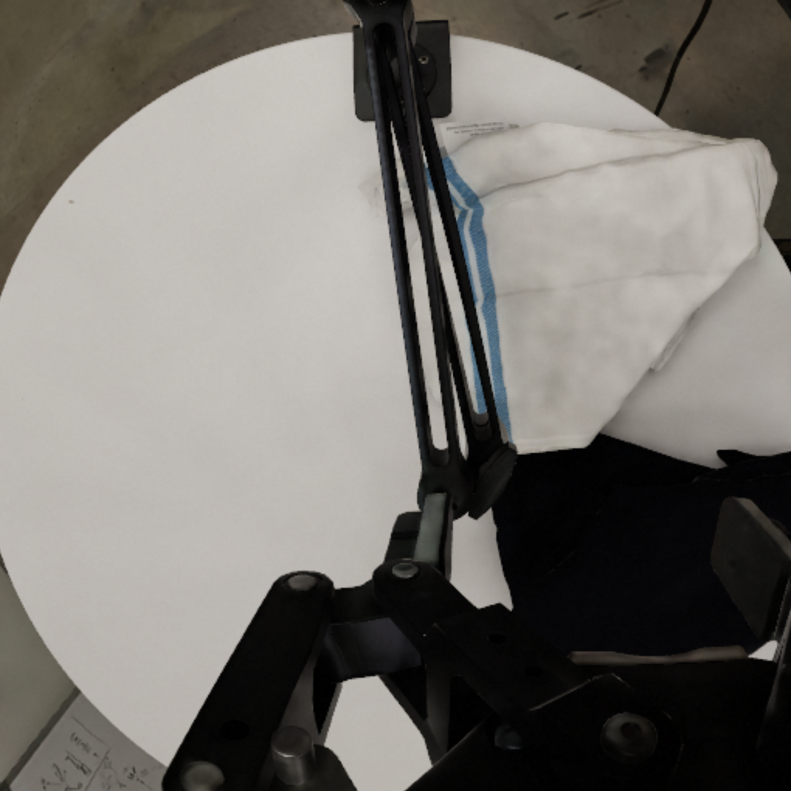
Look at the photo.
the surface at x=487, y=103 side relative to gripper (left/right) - Left.
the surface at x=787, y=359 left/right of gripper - Right.
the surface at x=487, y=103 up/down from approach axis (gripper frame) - Up by 18.4 cm.
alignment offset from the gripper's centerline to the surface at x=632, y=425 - Right by 10.8 cm; down by 7.9 cm.
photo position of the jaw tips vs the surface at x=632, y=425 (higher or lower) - Lower.
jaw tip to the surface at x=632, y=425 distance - 37.1 cm.
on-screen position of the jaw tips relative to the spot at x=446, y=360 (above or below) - Below.
